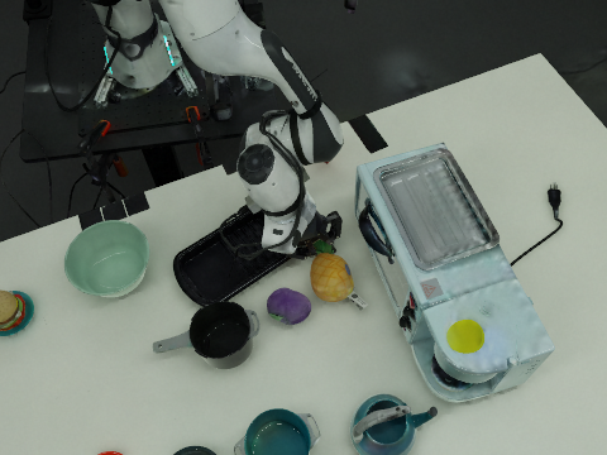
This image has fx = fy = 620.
[request] Range to the light blue toaster oven @ [476, 311] in feet?
[reply] 3.4 ft.
[request] Can you estimate how far the teal plate @ [22, 325] is from the point at [530, 142] in feet?
[reply] 3.9 ft.
[request] Which sits closer to the camera, the point at [10, 167] or the teal plate @ [22, 325], in this frame?
[reply] The teal plate @ [22, 325].
[request] Please identify which of the light green bowl @ [94, 258] and the teal toy kettle @ [381, 436] is nearest the camera.
[reply] The teal toy kettle.
[request] What's the depth of the orange toy pineapple @ [325, 286] in this frame in feet?
[reply] 4.0 ft.
[request] what depth is the teal pot @ [288, 425] at
Give it in feet.
[reply] 3.8 ft.
